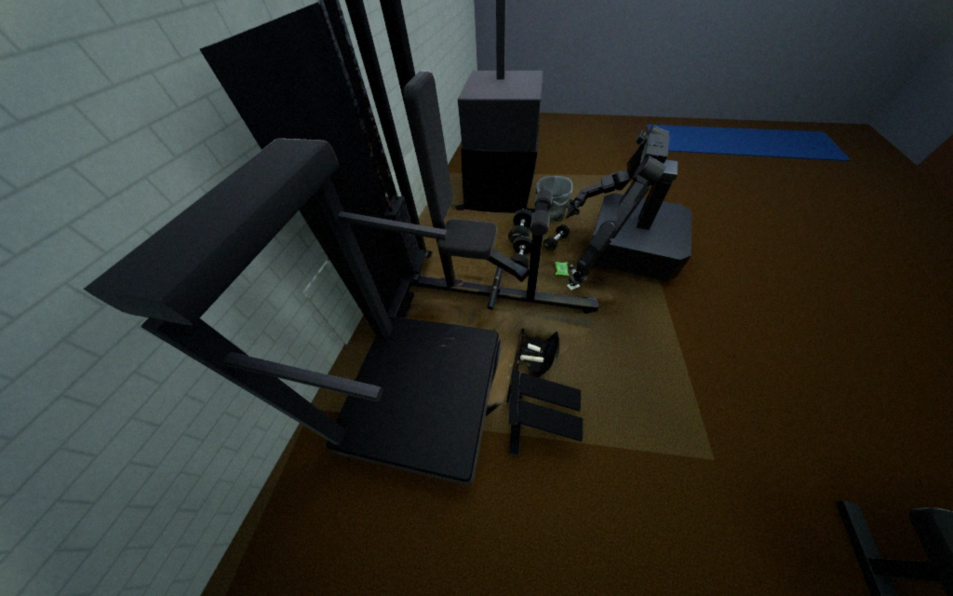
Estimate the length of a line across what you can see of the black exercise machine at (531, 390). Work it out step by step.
Real size ≈ 36.0 cm
Opposite edges: (508, 392), (576, 389)
Size in the image = √((576 − 508)² + (392 − 389)²) = 68 px
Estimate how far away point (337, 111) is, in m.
1.354
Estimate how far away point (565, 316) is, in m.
2.002
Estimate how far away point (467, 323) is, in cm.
201.3
